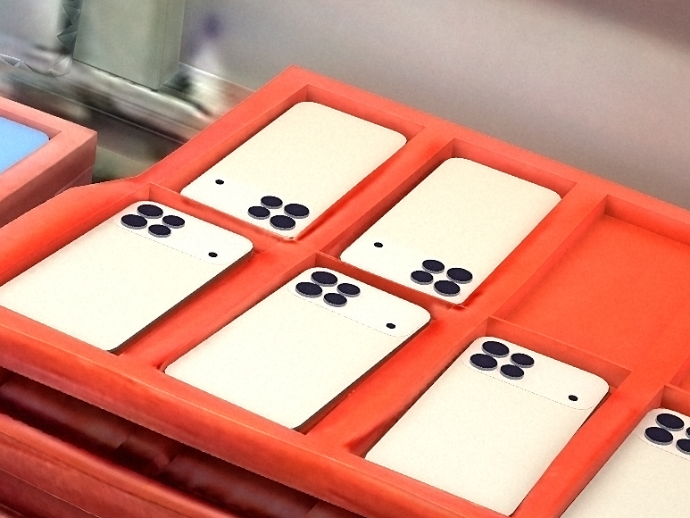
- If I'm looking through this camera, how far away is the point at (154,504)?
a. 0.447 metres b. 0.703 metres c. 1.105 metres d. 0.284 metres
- c
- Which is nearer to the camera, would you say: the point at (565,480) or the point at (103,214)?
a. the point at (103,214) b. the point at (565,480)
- b
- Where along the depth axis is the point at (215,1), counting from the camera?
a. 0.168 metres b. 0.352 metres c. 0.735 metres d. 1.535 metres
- d
